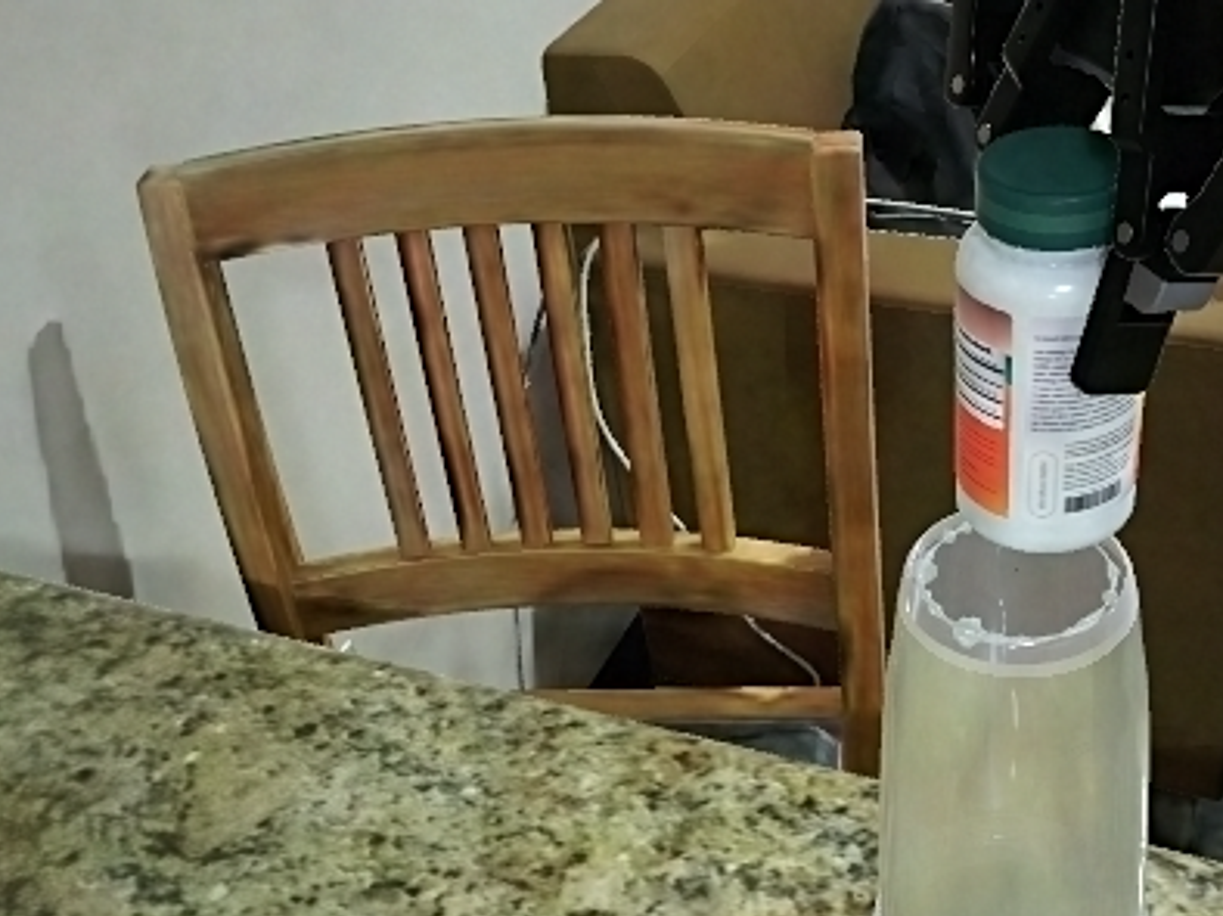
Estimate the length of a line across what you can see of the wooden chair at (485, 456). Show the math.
True span ~ 46.2 cm
Edges: (208, 469), (874, 439)
Span in pixels = sqrt((874 - 208)**2 + (469 - 439)**2) = 667 px
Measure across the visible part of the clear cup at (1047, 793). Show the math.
True span ~ 8.5 cm
Edges: (879, 793), (1147, 793)
Span in pixels = 1147 - 879 = 268 px
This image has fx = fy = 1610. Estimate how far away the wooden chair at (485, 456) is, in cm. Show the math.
Distance from the camera = focal length * true span / span in pixels = 1610 * 46.2 / 667 = 111.5 cm
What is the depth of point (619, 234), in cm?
104.8
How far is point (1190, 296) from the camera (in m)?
0.377
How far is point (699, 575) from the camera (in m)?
1.182
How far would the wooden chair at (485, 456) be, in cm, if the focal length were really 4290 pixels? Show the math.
Distance from the camera = focal length * true span / span in pixels = 4290 * 46.2 / 667 = 297.1 cm
